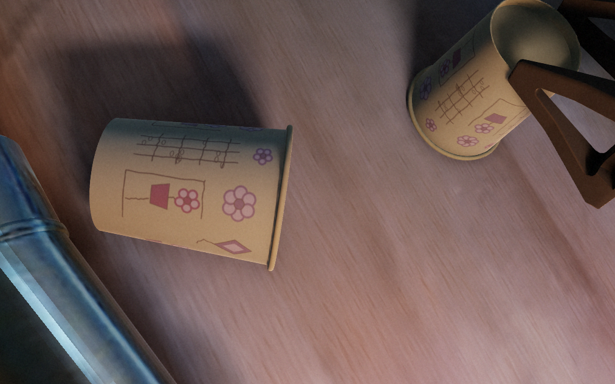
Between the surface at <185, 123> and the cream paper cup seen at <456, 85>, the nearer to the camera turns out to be the surface at <185, 123>.
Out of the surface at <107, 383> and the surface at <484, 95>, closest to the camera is the surface at <107, 383>.
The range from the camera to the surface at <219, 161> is 0.213 m.
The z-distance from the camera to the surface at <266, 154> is 0.216 m.
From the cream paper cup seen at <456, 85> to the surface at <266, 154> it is 0.127 m.
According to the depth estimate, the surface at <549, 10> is 0.264 m from the camera.
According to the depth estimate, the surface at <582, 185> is 0.240 m from the camera.
